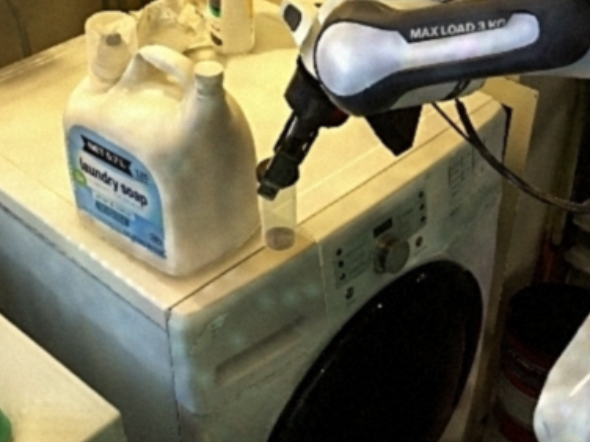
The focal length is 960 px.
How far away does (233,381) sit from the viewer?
1211 mm

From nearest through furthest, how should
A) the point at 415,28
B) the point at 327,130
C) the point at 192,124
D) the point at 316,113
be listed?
the point at 415,28 < the point at 316,113 < the point at 192,124 < the point at 327,130

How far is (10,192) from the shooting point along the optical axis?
130.6cm

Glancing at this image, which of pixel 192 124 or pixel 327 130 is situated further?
pixel 327 130

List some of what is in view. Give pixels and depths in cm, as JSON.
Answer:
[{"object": "detergent drawer", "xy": [220, 353], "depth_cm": 117.6}, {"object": "clear dosing cup", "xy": [116, 35], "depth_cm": 111.0}, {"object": "washing machine round door", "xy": [419, 361], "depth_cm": 148.5}, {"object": "clear small jar", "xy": [286, 209], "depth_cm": 109.7}, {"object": "white bottle", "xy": [226, 3], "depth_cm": 157.4}, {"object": "white container", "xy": [198, 170], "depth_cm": 109.5}]

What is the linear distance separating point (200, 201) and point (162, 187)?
51 mm

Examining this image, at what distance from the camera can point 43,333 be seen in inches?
57.24

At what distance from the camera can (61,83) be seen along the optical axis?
154.5 centimetres

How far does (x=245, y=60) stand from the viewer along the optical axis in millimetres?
1612

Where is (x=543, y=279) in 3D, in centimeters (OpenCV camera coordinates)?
(57.5, 13.6, 220.8)

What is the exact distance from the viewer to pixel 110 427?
1104mm

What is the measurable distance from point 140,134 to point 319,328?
378 millimetres

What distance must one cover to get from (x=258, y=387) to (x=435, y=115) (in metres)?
0.517

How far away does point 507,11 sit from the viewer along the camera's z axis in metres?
0.702

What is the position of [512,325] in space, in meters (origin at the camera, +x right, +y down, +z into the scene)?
(0.415, 0.199, 1.824)

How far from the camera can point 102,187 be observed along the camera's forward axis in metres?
1.174

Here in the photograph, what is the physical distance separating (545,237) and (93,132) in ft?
4.116

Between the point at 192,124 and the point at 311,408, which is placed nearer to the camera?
the point at 192,124
